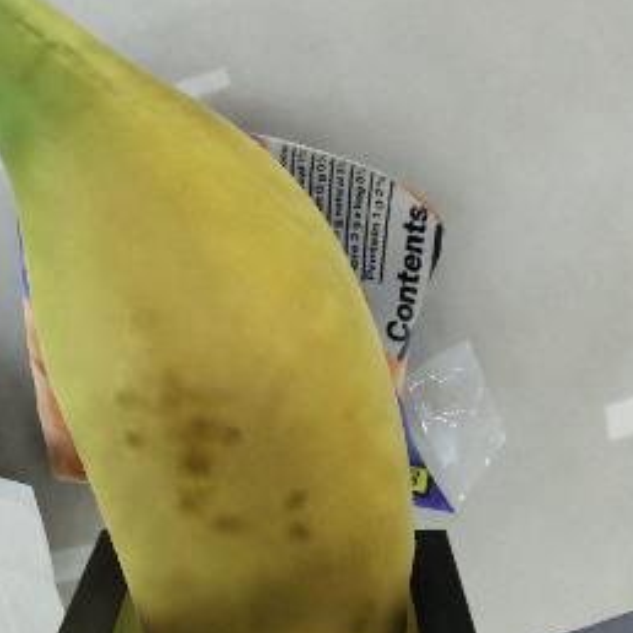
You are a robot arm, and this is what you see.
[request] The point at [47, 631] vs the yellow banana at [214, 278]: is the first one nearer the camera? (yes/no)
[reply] No.
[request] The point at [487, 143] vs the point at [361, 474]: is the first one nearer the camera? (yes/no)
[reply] No.
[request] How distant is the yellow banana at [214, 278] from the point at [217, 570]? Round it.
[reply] 3 cm.
